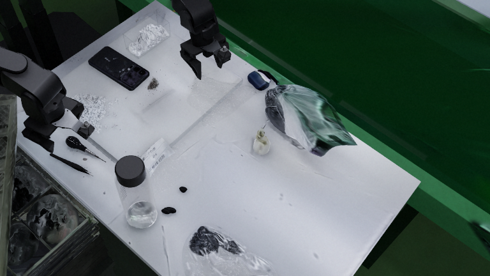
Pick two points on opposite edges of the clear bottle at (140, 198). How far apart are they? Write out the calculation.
Physical size ≈ 6.8 cm
Edges: (121, 204), (153, 195)
Size in the image = sqrt((153 - 121)^2 + (204 - 195)^2) = 33 px
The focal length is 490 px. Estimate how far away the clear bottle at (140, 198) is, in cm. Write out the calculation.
Depth = focal length * physical size / size in the image = 490 * 6.8 / 33 = 101.0 cm
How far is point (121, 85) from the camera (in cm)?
132.1
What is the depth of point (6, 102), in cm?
117.2
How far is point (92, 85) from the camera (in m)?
1.319
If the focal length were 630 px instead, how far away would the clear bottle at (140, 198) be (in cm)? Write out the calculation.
Depth = focal length * physical size / size in the image = 630 * 6.8 / 33 = 129.8 cm
